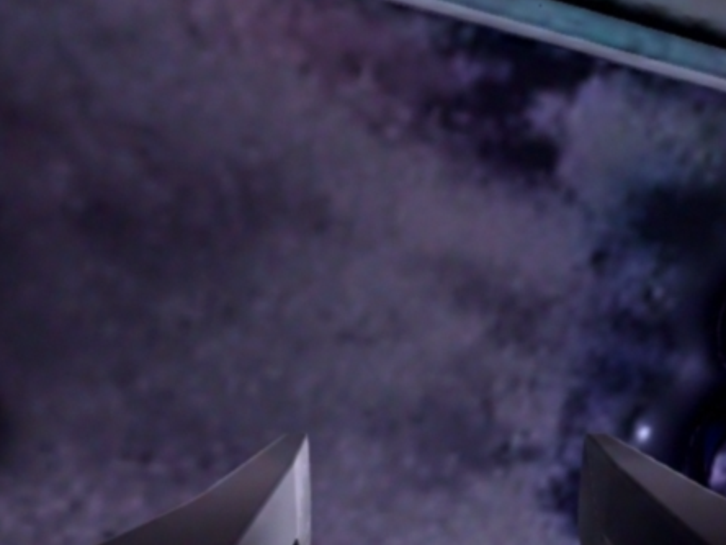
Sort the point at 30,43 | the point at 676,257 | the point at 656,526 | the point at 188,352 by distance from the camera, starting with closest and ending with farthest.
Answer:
the point at 656,526
the point at 30,43
the point at 188,352
the point at 676,257

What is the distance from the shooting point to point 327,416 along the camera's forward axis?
206 mm

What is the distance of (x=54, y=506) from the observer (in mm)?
197

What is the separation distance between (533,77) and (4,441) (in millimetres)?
116

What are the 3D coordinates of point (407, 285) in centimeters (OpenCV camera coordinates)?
(0.9, 0.2, 20.3)

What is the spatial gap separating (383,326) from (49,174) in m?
0.07

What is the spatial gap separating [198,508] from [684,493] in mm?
47

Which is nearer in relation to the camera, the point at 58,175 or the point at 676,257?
the point at 58,175

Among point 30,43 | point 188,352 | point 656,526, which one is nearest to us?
point 656,526

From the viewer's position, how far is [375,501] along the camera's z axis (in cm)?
21.4

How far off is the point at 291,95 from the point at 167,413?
0.205 ft

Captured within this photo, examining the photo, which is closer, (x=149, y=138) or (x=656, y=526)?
(x=656, y=526)

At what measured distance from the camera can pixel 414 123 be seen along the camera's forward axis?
0.20 metres

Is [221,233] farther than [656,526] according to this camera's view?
Yes

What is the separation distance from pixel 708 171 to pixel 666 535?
13.2 centimetres

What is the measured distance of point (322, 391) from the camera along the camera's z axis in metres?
0.20

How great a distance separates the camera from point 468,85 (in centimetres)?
19.5

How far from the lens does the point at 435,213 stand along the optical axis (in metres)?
0.20

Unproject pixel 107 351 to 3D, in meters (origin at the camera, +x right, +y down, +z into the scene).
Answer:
(-0.046, 0.014, 0.192)

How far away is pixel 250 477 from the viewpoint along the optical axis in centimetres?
11.1

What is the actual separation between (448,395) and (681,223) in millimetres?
59

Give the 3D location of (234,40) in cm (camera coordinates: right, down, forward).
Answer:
(-2.2, -3.9, 18.2)

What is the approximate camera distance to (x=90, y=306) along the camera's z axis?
18.9cm
